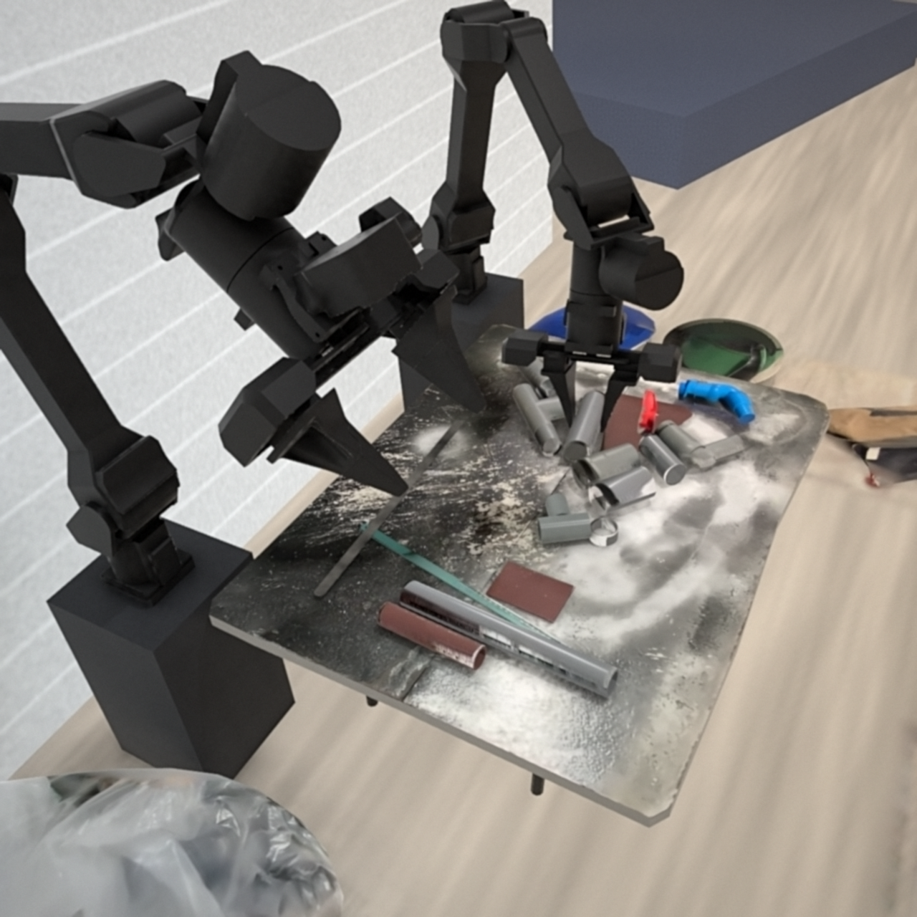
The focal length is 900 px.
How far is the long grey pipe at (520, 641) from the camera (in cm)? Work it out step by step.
True span ≈ 20.7 cm
Edges: (402, 588), (616, 684)
Span in pixels = √((616 - 402)² + (684 - 588)²) = 235 px
Distance = focal length × true span / span in pixels = 900 × 20.7 / 235 = 79.3 cm
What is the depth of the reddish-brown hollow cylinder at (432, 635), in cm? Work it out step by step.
True span ≈ 10.3 cm
Edges: (379, 611), (484, 660)
Span in pixels = √((484 - 379)² + (660 - 611)²) = 116 px
Distance = focal length × true span / span in pixels = 900 × 10.3 / 116 = 79.9 cm
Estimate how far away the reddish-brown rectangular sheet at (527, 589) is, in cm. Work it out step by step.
True span ≈ 7.0 cm
Edges: (497, 576), (564, 605)
Span in pixels = √((564 - 497)² + (605 - 576)²) = 73 px
Distance = focal length × true span / span in pixels = 900 × 7.0 / 73 = 86.3 cm
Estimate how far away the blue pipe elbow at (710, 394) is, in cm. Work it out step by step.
True span ≈ 8.8 cm
Edges: (679, 384), (754, 410)
Span in pixels = √((754 - 679)² + (410 - 384)²) = 79 px
Distance = focal length × true span / span in pixels = 900 × 8.8 / 79 = 100.3 cm
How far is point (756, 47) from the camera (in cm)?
241.3
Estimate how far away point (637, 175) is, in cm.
220.0
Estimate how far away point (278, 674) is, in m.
1.004
